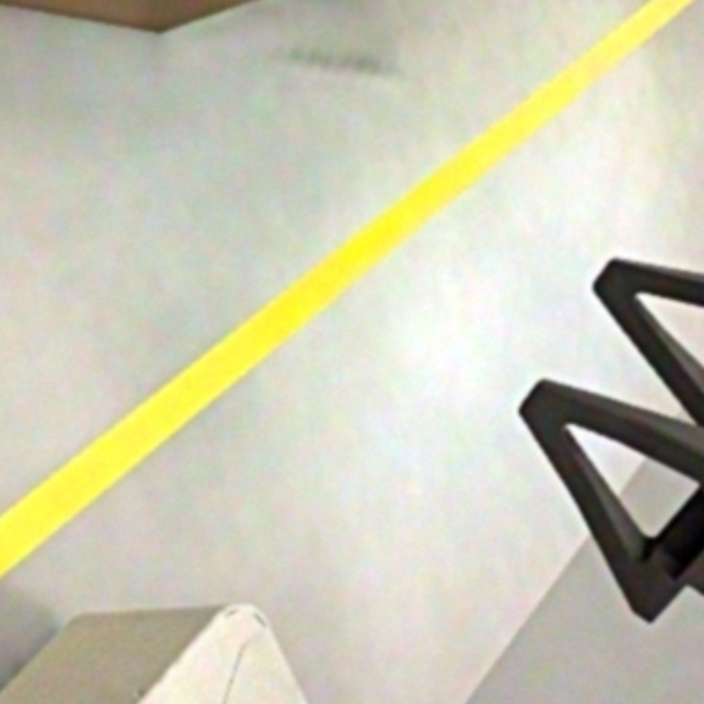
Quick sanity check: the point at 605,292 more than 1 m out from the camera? No
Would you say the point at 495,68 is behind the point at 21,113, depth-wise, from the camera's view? Yes
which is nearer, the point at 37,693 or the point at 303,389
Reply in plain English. The point at 37,693, by the look of it.
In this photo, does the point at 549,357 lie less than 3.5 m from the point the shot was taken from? Yes
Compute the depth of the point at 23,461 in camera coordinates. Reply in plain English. Approximately 1.66 m.
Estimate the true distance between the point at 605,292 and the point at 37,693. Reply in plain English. 0.99 m or so.
